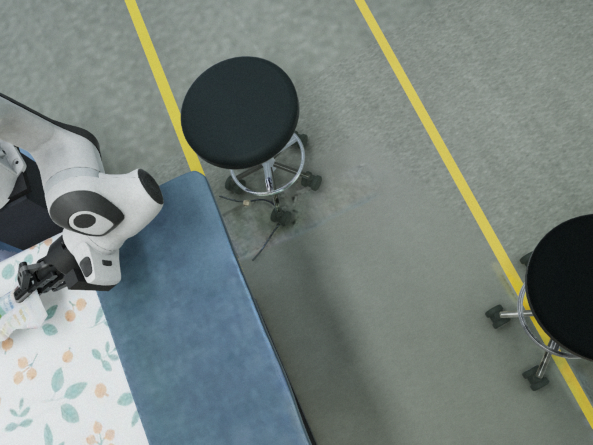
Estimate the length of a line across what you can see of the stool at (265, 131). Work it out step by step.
Physical size ≈ 25.9 cm
Endpoints: (222, 168), (299, 103)
Size in pixels = sqrt((299 - 222)^2 + (168 - 103)^2) = 101 px
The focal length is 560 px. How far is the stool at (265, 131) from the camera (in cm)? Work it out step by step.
Distance = focal length * physical size / size in pixels = 560 * 25.9 / 101 = 143.6 cm
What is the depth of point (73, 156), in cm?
86.4
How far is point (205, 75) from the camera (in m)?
1.51
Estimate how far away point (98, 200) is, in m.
0.84
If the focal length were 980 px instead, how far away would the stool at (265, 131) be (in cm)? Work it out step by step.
Distance = focal length * physical size / size in pixels = 980 * 25.9 / 101 = 251.3 cm
